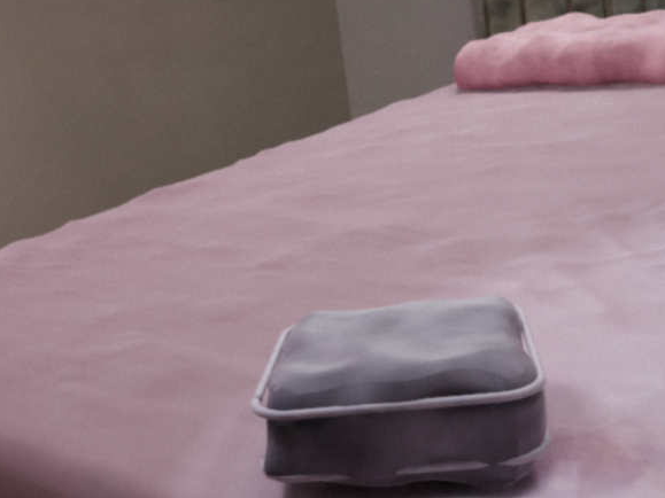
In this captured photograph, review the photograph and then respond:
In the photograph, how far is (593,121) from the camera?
1637mm

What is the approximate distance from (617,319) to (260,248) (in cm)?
51.5

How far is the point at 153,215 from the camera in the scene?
1512 millimetres

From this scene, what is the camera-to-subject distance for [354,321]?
71.3 centimetres

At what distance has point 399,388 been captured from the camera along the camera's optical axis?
596 millimetres

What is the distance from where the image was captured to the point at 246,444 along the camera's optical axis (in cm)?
72.6

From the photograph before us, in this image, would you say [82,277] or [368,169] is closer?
[82,277]

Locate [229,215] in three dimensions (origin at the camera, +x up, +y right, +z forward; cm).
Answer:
(4.7, -14.4, 143.4)

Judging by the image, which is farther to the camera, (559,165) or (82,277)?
(559,165)

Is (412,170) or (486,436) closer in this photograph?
(486,436)

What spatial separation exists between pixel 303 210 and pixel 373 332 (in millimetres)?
739

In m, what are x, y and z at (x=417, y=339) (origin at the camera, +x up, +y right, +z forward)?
(-0.058, 0.054, 0.659)

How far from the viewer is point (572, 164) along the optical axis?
1406 mm

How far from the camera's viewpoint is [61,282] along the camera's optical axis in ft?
4.050

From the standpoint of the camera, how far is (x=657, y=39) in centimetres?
182.2

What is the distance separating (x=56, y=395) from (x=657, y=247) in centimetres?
60.2

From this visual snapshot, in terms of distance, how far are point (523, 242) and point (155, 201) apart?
694mm

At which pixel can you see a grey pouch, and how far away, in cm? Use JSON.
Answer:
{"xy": [470, 368], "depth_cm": 60.0}
